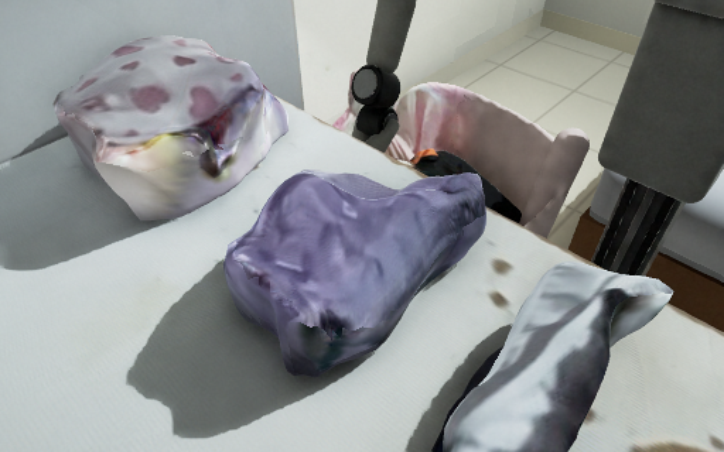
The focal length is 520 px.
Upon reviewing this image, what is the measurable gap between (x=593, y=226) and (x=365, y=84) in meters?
1.187

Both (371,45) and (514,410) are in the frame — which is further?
(371,45)

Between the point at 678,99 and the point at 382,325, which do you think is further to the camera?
the point at 678,99

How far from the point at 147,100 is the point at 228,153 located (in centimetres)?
5.3

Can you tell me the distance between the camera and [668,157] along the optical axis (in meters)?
0.790

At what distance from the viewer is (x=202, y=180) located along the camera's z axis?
0.304 m

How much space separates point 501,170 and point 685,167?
513 mm

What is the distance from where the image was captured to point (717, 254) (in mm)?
1484

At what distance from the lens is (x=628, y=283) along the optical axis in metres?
0.198

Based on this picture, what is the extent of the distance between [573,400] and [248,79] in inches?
9.88

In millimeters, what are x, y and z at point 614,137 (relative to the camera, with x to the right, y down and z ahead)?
(401, -140, 834)

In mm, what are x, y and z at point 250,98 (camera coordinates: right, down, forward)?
(-66, -76, 311)

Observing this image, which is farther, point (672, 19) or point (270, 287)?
point (672, 19)

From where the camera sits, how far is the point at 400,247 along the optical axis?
236 mm

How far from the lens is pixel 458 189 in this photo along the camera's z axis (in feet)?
0.844

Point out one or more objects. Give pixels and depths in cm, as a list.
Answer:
- lilac crumpled garment (314, 288): 21.5 cm
- small grey folded garment (543, 415): 15.4 cm

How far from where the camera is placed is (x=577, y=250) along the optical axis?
1820 millimetres

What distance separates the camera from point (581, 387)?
15.9 centimetres
